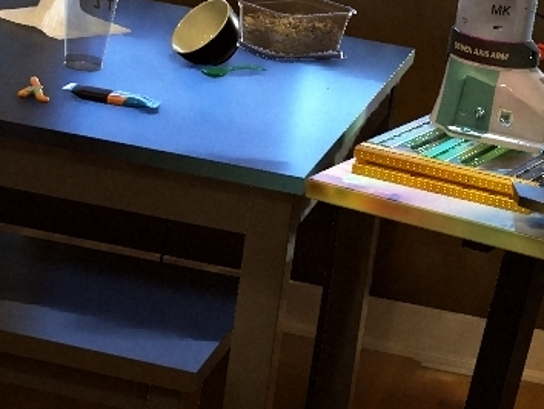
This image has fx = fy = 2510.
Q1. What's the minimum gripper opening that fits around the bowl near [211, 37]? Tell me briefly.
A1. My estimate is 0.10 m.

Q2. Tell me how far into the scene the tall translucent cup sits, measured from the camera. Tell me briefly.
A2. I'd say 3.72 m.

